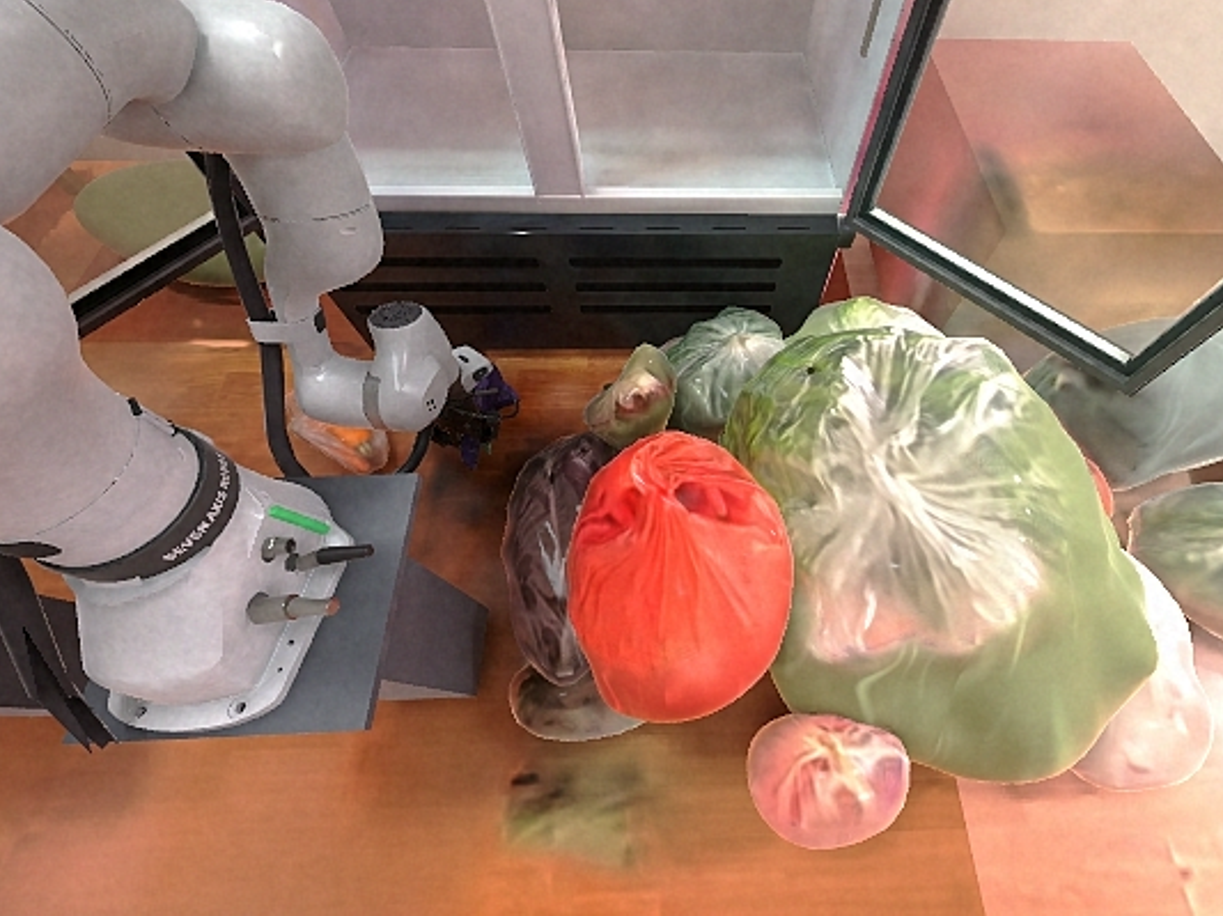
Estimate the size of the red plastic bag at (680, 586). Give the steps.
Physical size ≈ 33.0 cm
Opposite edges: (680, 432), (680, 720)
Size in pixels = 720 − 432 = 288 px
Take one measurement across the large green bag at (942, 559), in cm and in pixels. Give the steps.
Physical size ≈ 57.6 cm
Opposite edges: (892, 326), (990, 782)
Size in pixels = √((990 − 892)² + (782 − 326)²) = 466 px
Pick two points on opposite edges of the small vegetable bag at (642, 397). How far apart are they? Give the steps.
Physical size ≈ 15.6 cm
Opposite edges: (605, 440), (672, 365)
Size in pixels = √((672 − 605)² + (440 − 365)²) = 101 px
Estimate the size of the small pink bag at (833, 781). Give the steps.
Physical size ≈ 18.8 cm
Opposite edges: (748, 781), (908, 781)
Size in pixels = 908 − 748 = 160 px
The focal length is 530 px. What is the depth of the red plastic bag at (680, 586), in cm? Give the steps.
Distance = focal length × physical size ÷ size in pixels = 530 × 33.0 ÷ 288 = 60.7 cm
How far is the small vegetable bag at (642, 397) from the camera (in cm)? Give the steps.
Distance = focal length × physical size ÷ size in pixels = 530 × 15.6 ÷ 101 = 81.9 cm
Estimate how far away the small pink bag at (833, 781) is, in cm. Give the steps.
Distance = focal length × physical size ÷ size in pixels = 530 × 18.8 ÷ 160 = 62.3 cm
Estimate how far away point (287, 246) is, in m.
0.553
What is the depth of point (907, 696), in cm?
62.2
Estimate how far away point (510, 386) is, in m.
1.105
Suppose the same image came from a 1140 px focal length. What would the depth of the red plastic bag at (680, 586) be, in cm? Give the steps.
Distance = focal length × physical size ÷ size in pixels = 1140 × 33.0 ÷ 288 = 130.6 cm
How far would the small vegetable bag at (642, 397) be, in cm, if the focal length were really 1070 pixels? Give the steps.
Distance = focal length × physical size ÷ size in pixels = 1070 × 15.6 ÷ 101 = 165.3 cm
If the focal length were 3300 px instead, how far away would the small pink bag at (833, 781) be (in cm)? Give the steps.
Distance = focal length × physical size ÷ size in pixels = 3300 × 18.8 ÷ 160 = 387.8 cm
